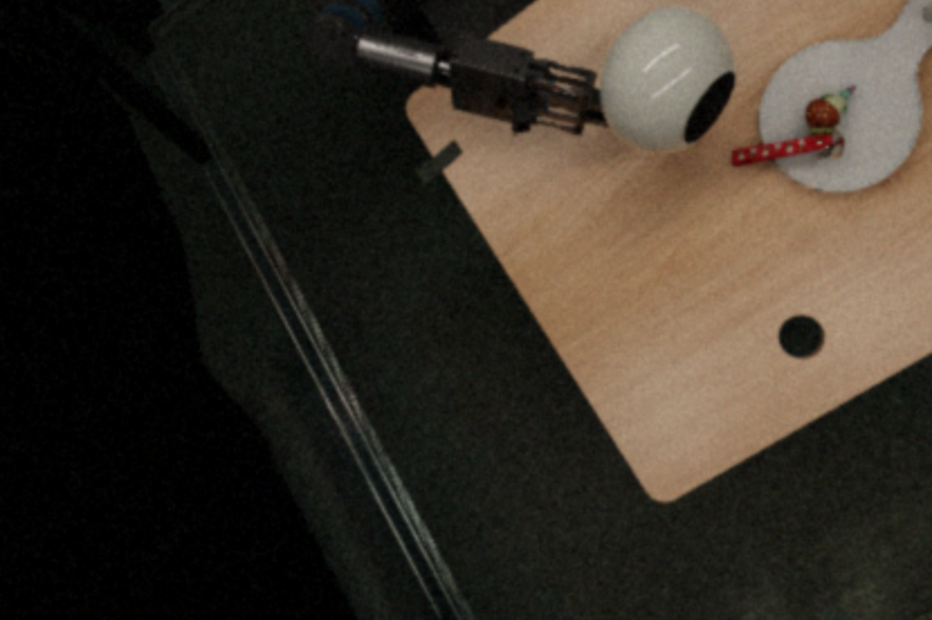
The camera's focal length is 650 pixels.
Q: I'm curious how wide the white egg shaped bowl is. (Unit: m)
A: 0.130 m
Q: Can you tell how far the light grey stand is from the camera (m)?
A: 0.711 m
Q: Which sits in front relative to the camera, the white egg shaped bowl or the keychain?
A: the white egg shaped bowl
